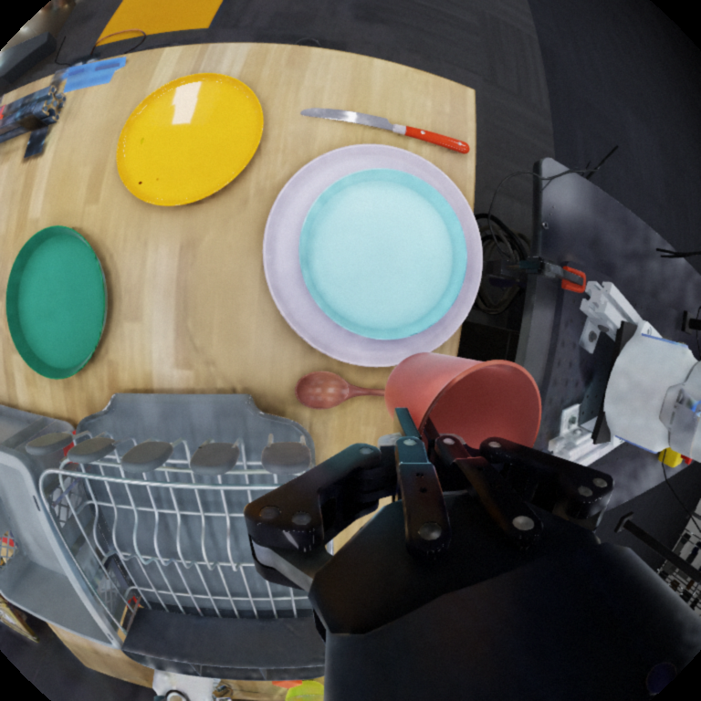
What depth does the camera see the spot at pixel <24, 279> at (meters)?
0.249 m

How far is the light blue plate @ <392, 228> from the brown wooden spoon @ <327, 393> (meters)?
0.198 m

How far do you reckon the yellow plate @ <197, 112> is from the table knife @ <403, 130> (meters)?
0.241 m

